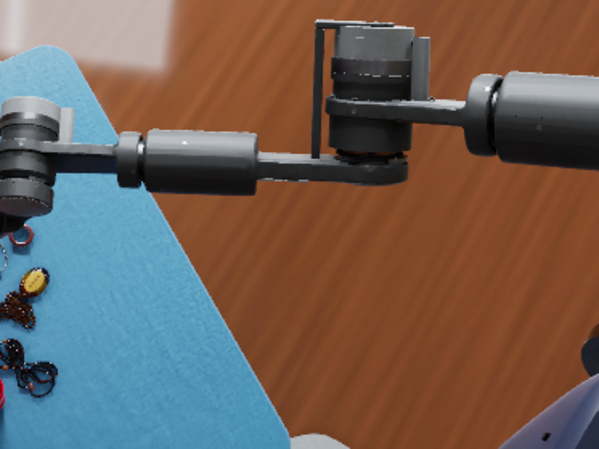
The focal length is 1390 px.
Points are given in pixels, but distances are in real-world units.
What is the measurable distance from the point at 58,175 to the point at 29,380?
251 millimetres

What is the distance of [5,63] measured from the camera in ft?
5.562

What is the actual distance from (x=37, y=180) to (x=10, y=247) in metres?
0.378

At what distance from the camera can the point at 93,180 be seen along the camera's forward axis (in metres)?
1.672

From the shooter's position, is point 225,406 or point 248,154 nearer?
point 248,154

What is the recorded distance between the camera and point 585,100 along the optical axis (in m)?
1.172

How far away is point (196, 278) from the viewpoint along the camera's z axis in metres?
1.660

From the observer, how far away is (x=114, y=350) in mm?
1615

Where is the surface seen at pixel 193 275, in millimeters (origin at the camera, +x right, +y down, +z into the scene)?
(-127, 60, 1660)

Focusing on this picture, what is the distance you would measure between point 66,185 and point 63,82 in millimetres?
133

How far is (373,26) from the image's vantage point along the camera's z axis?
125.8cm

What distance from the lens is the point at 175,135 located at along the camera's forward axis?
1282mm

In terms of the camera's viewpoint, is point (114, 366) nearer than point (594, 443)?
No

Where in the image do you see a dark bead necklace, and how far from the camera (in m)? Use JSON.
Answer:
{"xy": [15, 361], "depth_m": 1.583}

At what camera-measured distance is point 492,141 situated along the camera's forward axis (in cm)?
123.0

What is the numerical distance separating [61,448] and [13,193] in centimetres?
42.0

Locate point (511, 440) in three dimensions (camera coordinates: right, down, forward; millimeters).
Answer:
(176, 179, 1142)

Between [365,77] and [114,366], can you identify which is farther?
[114,366]
